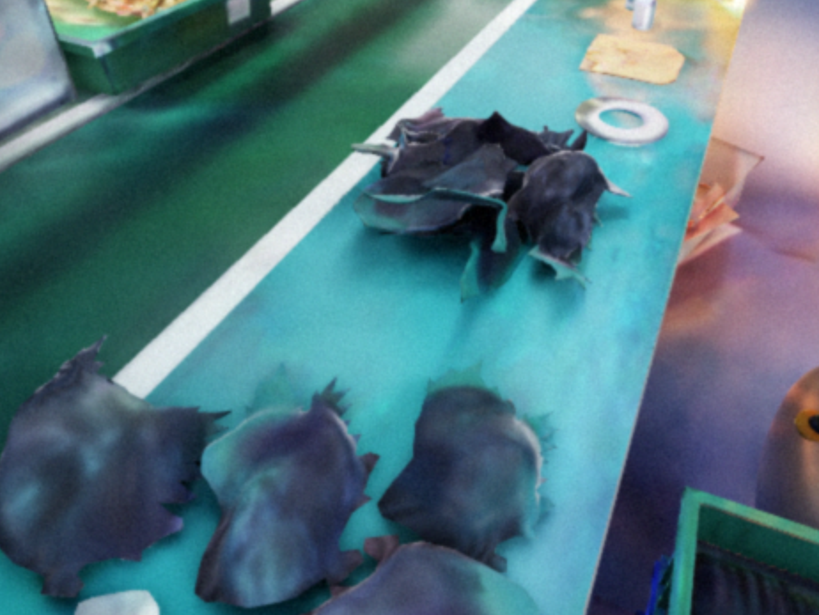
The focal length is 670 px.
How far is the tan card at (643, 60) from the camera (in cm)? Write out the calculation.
Real size ≈ 16.2 cm
Edge pixels: (587, 50), (680, 68)
Size in pixels = sqrt((680 - 587)^2 + (68 - 50)^2) = 95 px
Depth = focal length * real size / size in pixels = 670 * 16.2 / 95 = 114.3 cm
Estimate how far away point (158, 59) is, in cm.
107.2
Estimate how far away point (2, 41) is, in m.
0.879
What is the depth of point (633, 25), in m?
1.290
